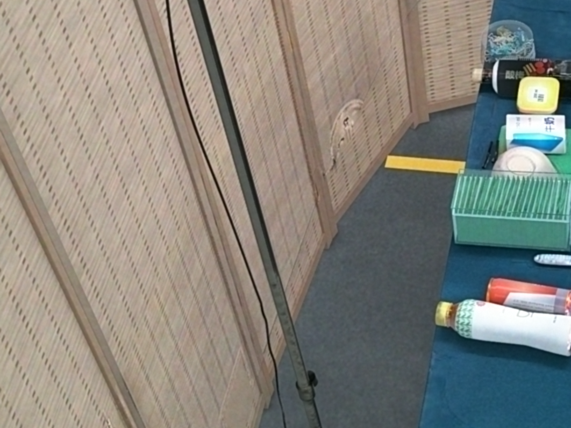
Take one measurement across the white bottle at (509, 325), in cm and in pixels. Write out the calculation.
Physical size ≈ 5.6 cm
Edge pixels: (507, 342), (513, 308)
Size in the image = √((513 - 507)² + (342 - 308)²) = 35 px
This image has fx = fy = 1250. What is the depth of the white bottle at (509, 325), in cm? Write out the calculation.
Depth = focal length · physical size / size in the image = 1250 · 5.6 / 35 = 200.0 cm
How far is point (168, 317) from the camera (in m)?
2.26
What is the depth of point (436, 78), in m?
3.38
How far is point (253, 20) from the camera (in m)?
2.55
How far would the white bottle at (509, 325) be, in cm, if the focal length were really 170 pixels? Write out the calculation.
Depth = focal length · physical size / size in the image = 170 · 5.6 / 35 = 27.2 cm
